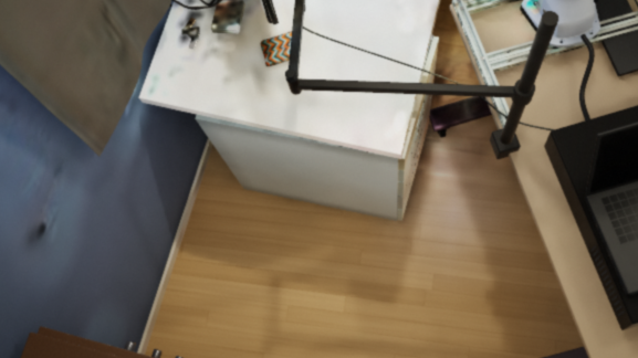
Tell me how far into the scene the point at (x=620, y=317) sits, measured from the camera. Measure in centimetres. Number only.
167
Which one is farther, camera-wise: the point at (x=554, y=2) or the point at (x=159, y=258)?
point at (x=159, y=258)
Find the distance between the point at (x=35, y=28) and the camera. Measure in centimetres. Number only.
146
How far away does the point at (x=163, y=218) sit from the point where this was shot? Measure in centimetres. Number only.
250
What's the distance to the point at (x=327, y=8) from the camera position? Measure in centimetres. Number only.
209
